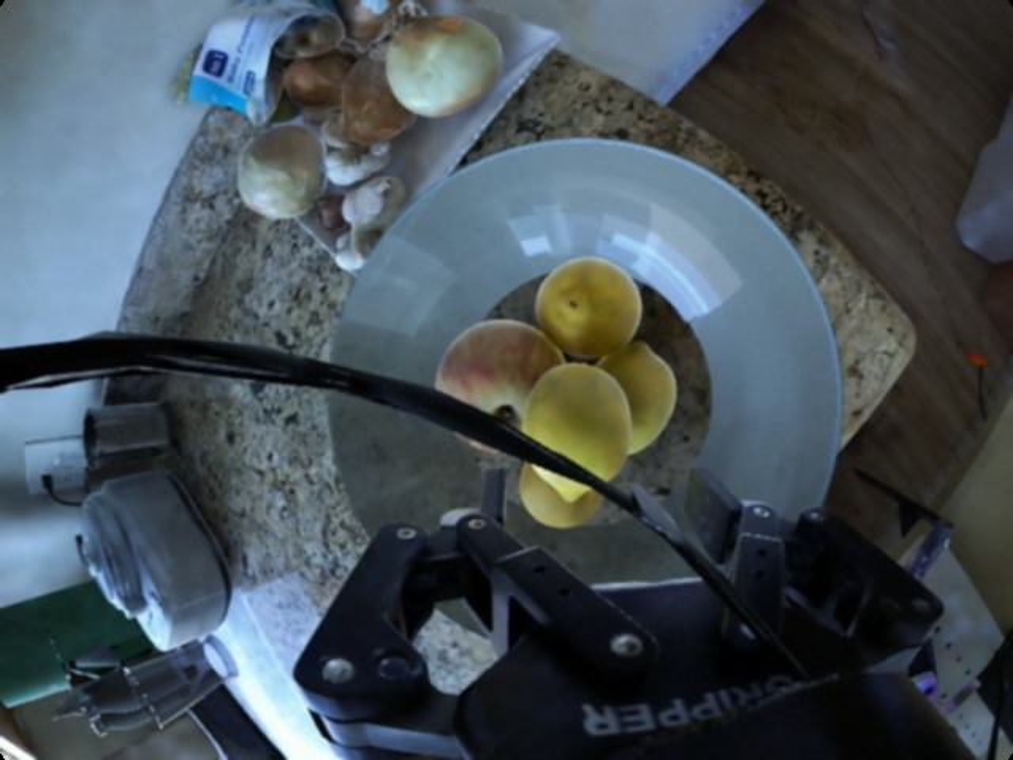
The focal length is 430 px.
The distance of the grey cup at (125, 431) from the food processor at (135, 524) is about 132 mm.
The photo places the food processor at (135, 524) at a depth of 386 mm.
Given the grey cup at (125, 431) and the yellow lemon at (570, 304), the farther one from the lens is the grey cup.
